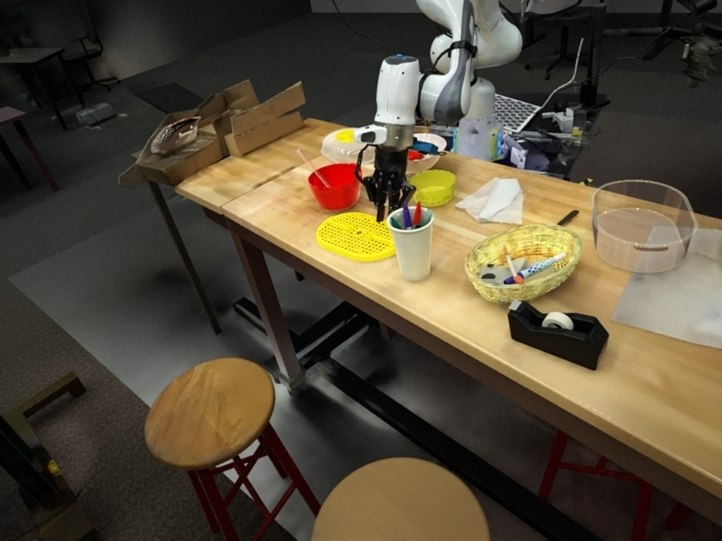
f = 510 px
The depth of the yellow strainer insert at (343, 251) exceeds that of the light yellow basket at (534, 287) by 25.2 cm.
The depth of the cardboard carton at (235, 134) exceeds that of the spot at (418, 243) by 69.6 cm.
The depth of the spot at (201, 154) exceeds that of the spot at (384, 246) by 53.1 cm.
